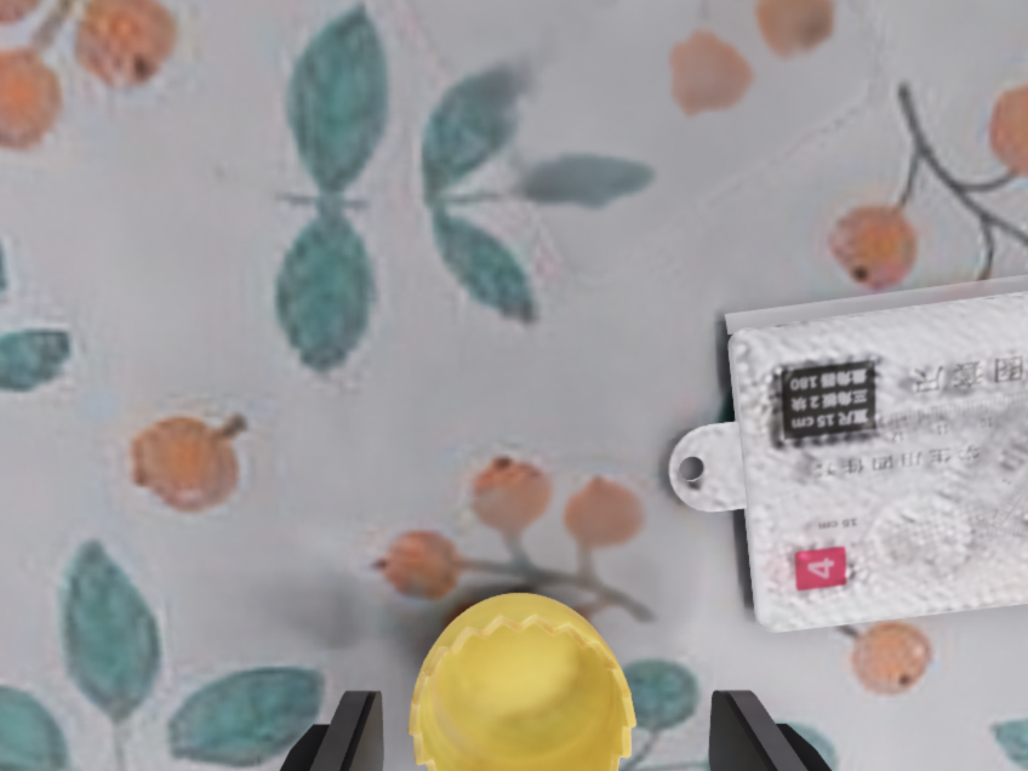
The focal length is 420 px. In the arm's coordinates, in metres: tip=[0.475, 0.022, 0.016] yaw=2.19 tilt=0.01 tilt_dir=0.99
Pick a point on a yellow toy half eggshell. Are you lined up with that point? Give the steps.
Yellow toy half eggshell: at (496, 697)
Spot straight below the gripper: (540, 672)
Error right in the picture ≈ -0.011 m
Error up in the picture ≈ -0.007 m
Picture right, in the arm's axes = (cos(yaw), sin(yaw)) = (cos(2.19), sin(2.19)) = (-0.580, 0.814)
Picture up, in the arm's axes = (-sin(yaw), cos(yaw)) = (-0.814, -0.580)
Move = error right × picture right + error up × picture up = -0.011 × (-0.580, 0.814) + (-0.007) × (-0.814, -0.580) = (0.012, -0.005) m
New position = tip + move = (0.475, 0.022) + (0.012, -0.005) = (0.487, 0.017) m
Length of the move = √(0.012² + (-0.005)²) = 0.013 m
Lined up (within 0.02 m)? 0.013 < 0.02, so yes
